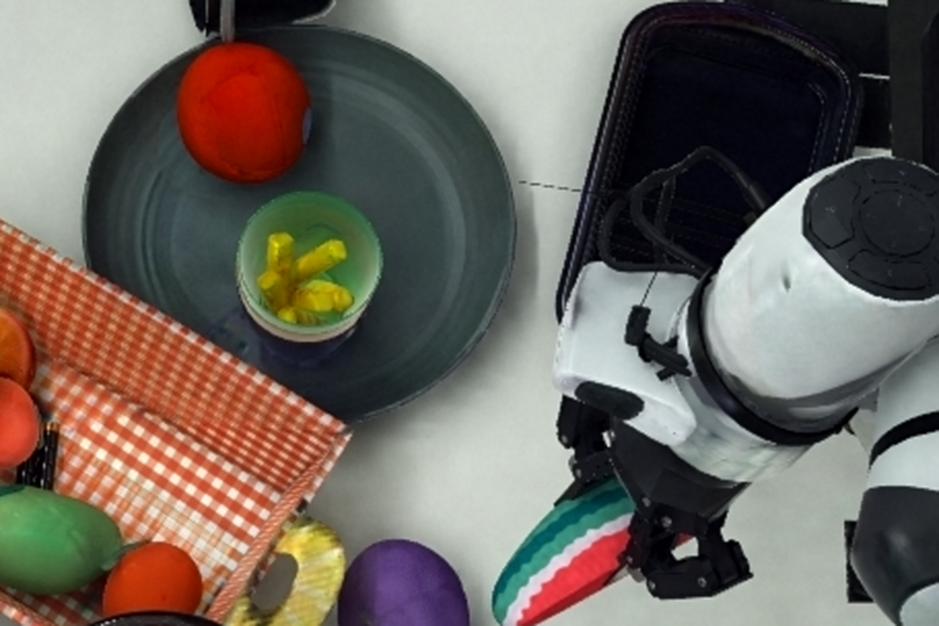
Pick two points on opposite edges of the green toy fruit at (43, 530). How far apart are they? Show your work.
Real size: about 5.7 cm
Endpoints: (27, 592), (54, 492)
Size in pixels = sqrt((54 - 27)^2 + (592 - 492)^2) = 104 px
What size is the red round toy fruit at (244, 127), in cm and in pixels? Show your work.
Real size: about 8.0 cm
Endpoints: (244, 43), (244, 182)
Size in pixels = 182 - 43 = 139 px
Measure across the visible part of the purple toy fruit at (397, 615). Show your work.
Real size: about 7.2 cm
Endpoints: (338, 615), (469, 615)
Size in pixels = 469 - 338 = 131 px
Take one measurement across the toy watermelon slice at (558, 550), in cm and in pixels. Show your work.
Real size: about 4.9 cm
Endpoints: (541, 521), (586, 599)
Size in pixels = sqrt((586 - 541)^2 + (599 - 521)^2) = 90 px
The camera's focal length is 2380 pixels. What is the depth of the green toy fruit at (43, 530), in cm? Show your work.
Depth = focal length * real size / size in pixels = 2380 * 5.7 / 104 = 130.4 cm
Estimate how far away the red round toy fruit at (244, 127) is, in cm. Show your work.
Depth = focal length * real size / size in pixels = 2380 * 8.0 / 139 = 137.0 cm
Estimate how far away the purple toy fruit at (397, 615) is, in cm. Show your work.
Depth = focal length * real size / size in pixels = 2380 * 7.2 / 131 = 130.8 cm
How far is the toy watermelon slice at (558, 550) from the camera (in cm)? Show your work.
Depth = focal length * real size / size in pixels = 2380 * 4.9 / 90 = 129.6 cm
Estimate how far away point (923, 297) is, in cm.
95.7
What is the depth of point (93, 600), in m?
1.331
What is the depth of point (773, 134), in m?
1.480
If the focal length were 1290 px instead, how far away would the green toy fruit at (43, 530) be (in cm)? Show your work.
Depth = focal length * real size / size in pixels = 1290 * 5.7 / 104 = 70.7 cm
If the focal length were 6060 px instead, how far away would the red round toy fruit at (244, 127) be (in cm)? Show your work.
Depth = focal length * real size / size in pixels = 6060 * 8.0 / 139 = 348.8 cm
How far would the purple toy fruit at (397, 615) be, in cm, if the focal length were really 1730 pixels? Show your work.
Depth = focal length * real size / size in pixels = 1730 * 7.2 / 131 = 95.1 cm
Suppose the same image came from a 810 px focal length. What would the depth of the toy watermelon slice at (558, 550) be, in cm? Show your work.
Depth = focal length * real size / size in pixels = 810 * 4.9 / 90 = 44.1 cm
